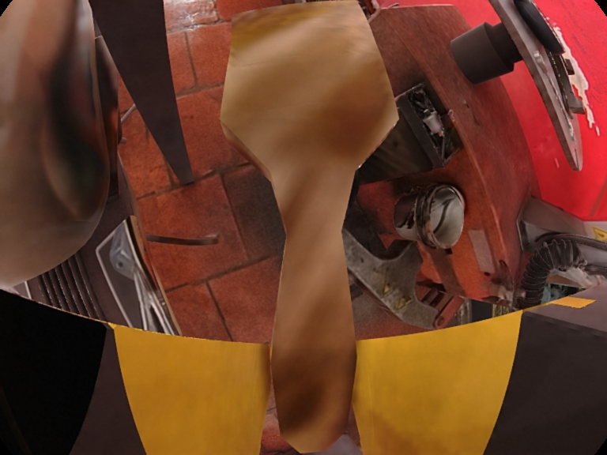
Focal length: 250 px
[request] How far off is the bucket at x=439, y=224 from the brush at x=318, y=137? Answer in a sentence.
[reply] I get 55.3 centimeters.
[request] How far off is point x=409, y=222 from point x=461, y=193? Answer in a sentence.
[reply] I get 14.3 centimeters.
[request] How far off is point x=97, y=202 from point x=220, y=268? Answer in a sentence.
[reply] I get 52.1 centimeters.
